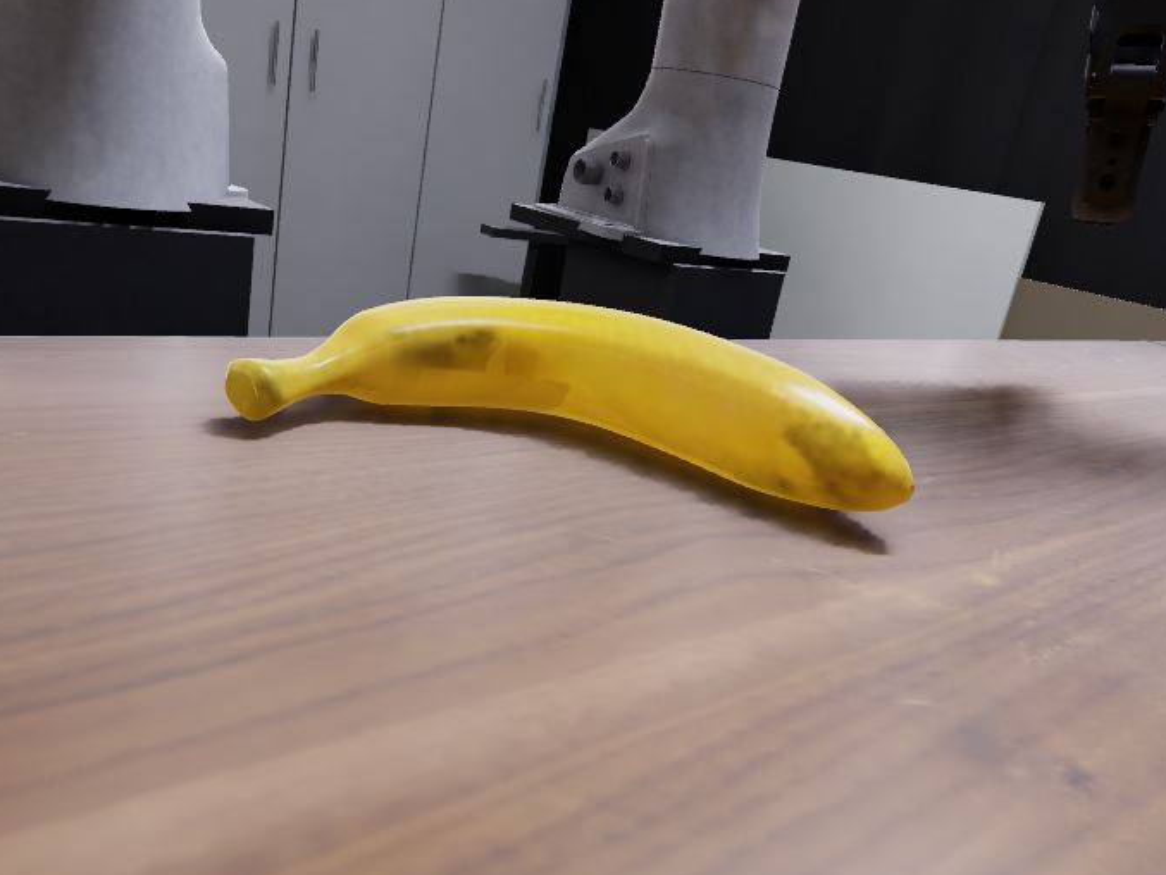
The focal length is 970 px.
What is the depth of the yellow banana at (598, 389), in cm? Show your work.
Actual span ≈ 14.8 cm
Endpoints: (318, 346), (886, 434)
Span in pixels = √((886 - 318)² + (434 - 346)²) = 575 px
Depth = focal length · actual span / span in pixels = 970 · 14.8 / 575 = 25.0 cm
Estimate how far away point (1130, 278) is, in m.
2.043
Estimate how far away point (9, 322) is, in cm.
49.1
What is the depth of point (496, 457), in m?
0.254
